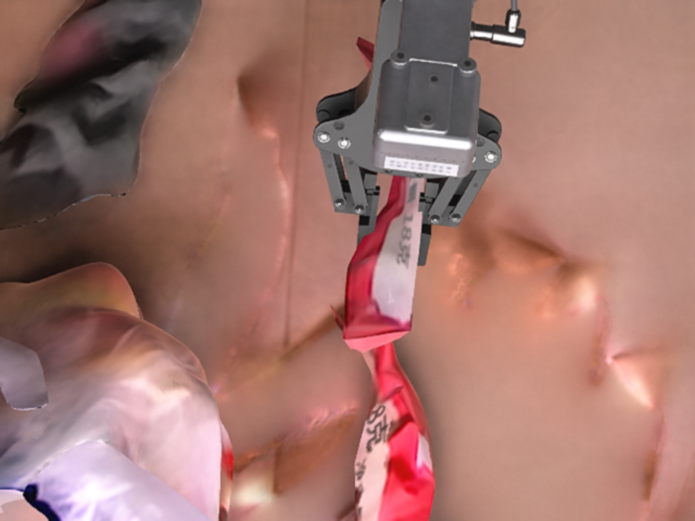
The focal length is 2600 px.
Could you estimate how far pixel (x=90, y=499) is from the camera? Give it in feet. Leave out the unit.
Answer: 3.9
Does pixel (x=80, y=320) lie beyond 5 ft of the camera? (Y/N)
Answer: N
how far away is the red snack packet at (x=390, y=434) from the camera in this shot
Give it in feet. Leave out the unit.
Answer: 4.3
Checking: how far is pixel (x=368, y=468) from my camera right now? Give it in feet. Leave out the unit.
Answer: 4.3
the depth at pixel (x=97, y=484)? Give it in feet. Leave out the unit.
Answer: 3.9
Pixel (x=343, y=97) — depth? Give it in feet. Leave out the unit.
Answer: 4.1
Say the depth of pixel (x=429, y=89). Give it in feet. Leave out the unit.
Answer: 3.6
